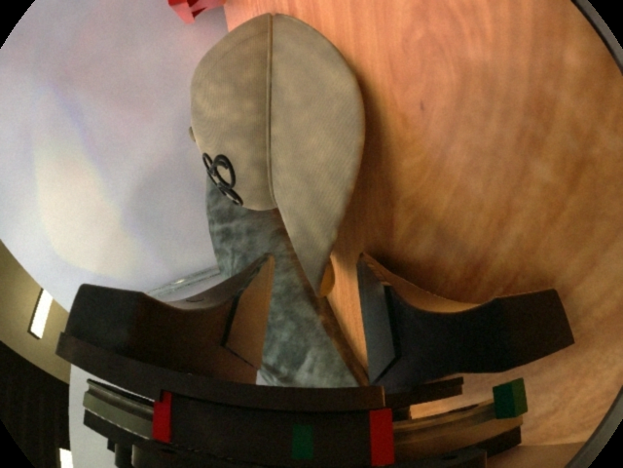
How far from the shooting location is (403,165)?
0.265 ft

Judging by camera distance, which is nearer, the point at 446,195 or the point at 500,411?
the point at 500,411

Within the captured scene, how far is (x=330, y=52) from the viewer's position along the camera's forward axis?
0.286 feet

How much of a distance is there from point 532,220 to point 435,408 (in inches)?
4.94

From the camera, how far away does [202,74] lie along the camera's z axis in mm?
135

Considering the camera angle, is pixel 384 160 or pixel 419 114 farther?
pixel 384 160

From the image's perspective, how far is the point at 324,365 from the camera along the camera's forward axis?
0.252 metres

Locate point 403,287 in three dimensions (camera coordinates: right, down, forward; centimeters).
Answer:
(3.5, 2.0, 8.9)

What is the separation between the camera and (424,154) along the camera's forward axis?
0.224 feet

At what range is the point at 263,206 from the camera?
0.586 feet

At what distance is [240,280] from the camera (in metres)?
0.098

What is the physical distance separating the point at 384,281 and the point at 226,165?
4.35 inches

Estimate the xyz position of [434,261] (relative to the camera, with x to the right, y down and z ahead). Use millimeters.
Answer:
(44, 10, 82)

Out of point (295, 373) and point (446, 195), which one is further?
point (295, 373)

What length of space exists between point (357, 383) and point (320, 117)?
0.234m

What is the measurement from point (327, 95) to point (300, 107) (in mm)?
18

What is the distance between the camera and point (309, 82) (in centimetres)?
9.7

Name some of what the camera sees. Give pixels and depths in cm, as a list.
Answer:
- beige cap (284, 152): 11.9 cm
